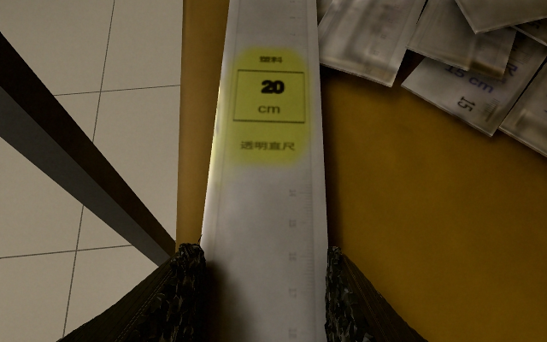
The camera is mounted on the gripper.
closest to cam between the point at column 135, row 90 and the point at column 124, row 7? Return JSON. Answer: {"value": "point at column 135, row 90"}
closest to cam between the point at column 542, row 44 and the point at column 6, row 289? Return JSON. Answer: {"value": "point at column 542, row 44"}
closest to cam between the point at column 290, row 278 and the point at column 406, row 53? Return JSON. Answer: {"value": "point at column 290, row 278"}
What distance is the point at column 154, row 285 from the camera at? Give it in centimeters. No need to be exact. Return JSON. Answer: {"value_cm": 7}
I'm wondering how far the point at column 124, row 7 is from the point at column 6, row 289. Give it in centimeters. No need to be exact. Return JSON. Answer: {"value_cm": 117}
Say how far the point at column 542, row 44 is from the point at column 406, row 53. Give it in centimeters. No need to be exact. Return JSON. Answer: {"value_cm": 6}
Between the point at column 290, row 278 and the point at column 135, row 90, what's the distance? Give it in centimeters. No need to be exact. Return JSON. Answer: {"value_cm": 140}
